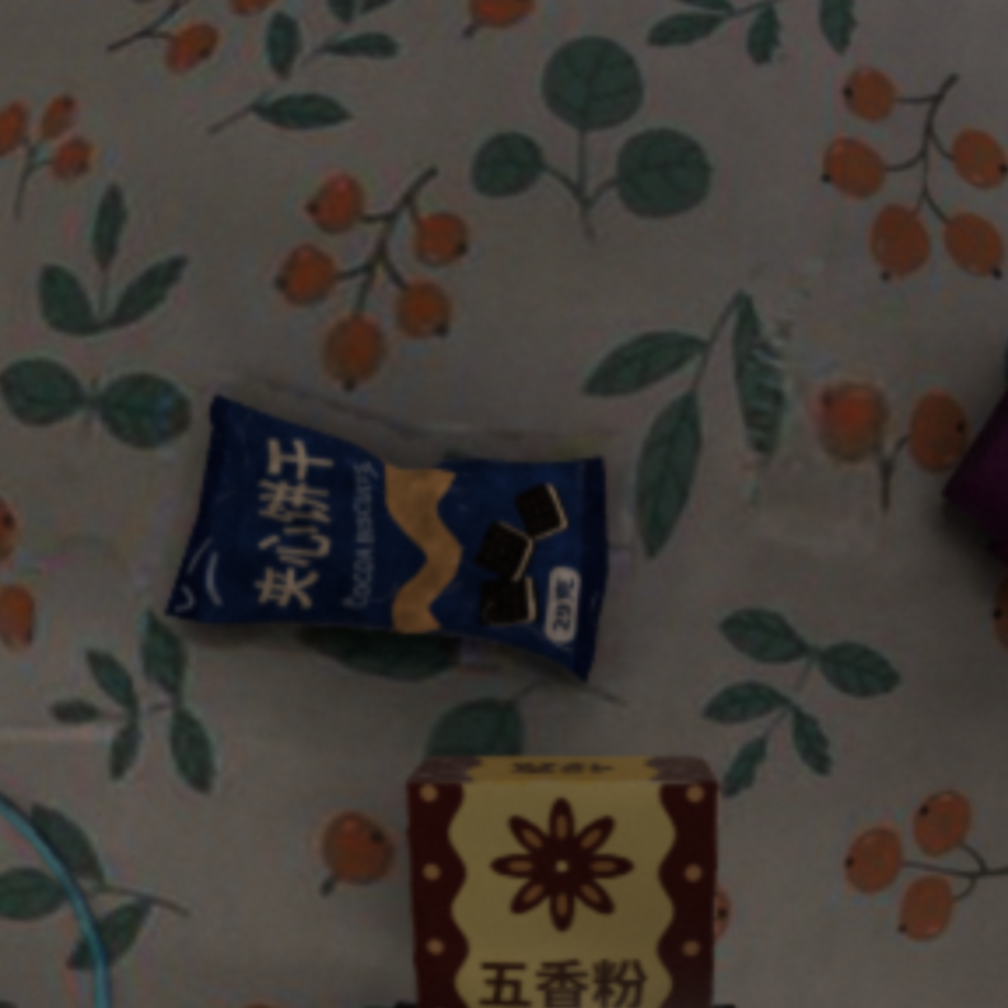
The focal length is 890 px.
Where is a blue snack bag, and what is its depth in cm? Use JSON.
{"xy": [344, 526], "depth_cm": 22.8}
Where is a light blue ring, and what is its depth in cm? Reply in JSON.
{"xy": [47, 848], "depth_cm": 25.2}
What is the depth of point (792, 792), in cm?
25.6
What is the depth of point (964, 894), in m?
0.258
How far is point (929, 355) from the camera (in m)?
0.248
